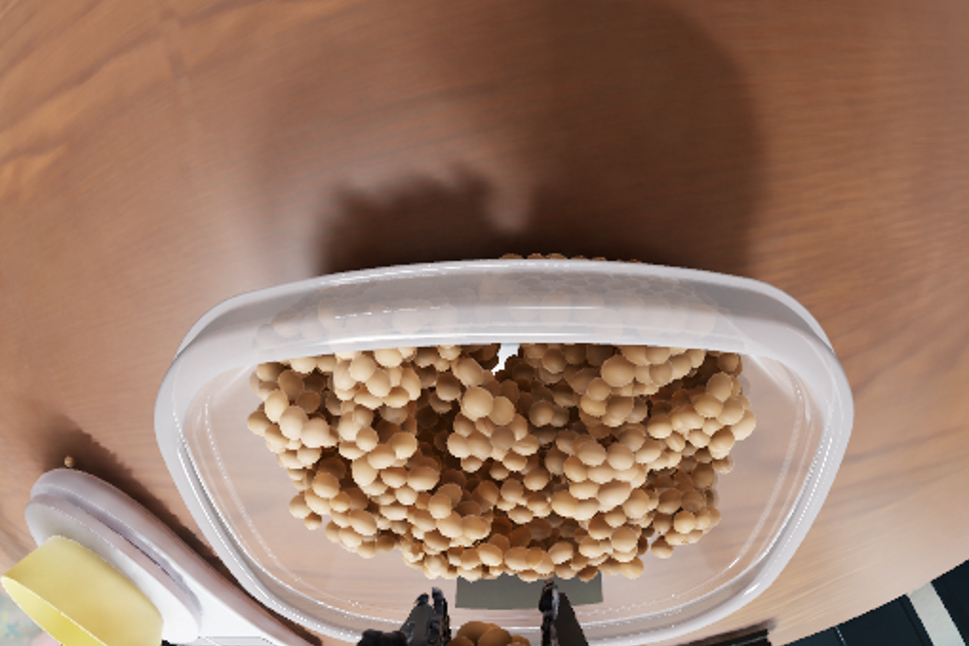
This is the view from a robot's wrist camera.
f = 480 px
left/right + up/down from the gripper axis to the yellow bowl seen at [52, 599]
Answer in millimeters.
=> To center the yellow bowl seen at [52, 599] on the tool axis, the gripper moves 233 mm left and 90 mm down.
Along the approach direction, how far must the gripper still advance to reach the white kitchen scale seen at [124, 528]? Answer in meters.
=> 0.074 m from the fingertips.
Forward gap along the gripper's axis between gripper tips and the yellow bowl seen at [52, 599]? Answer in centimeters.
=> 1.7 cm ahead.
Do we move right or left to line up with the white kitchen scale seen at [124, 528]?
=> For the white kitchen scale seen at [124, 528], it's left.
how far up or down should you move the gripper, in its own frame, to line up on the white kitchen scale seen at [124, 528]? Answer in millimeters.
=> The up/down offset of the white kitchen scale seen at [124, 528] from the tool axis, in the gripper's own frame, is 79 mm down.
